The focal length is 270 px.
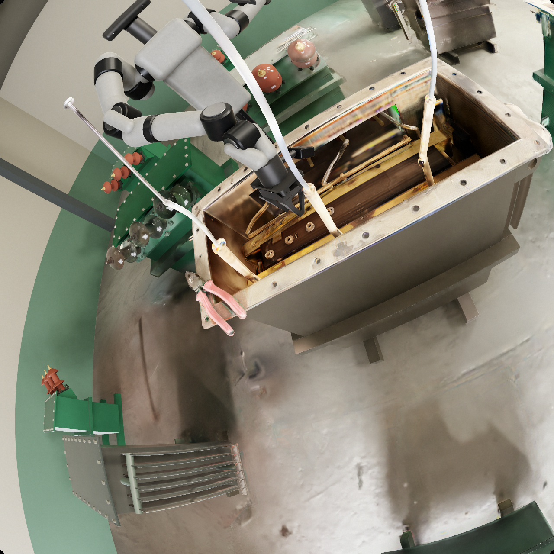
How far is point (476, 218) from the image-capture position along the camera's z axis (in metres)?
0.46

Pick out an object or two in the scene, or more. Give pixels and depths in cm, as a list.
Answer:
- open grey transformer tank (428, 236): 48.4 cm
- pink handled pliers (230, 299): 50.8 cm
- grey ribbed transformer tank (131, 473): 69.7 cm

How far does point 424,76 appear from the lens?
425 millimetres

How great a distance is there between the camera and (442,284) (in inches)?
25.52

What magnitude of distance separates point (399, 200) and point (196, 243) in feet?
1.62

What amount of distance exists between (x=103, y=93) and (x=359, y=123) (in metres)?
0.65

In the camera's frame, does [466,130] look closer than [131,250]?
Yes

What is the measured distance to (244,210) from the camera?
2.347 ft

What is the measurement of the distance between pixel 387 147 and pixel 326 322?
52.9 centimetres

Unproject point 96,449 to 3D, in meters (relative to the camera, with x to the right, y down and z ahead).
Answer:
(-0.695, 0.665, 0.711)

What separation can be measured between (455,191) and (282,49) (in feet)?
4.83

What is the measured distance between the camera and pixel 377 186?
561 mm

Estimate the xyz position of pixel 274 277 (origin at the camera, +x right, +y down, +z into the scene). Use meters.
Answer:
(-0.005, 0.000, 0.484)

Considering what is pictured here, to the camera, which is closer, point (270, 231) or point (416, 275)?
point (416, 275)

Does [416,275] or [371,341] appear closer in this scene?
[416,275]

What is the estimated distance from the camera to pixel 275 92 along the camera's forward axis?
1.29m

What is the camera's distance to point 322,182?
24.53 inches

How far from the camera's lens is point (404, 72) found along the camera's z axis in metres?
0.44
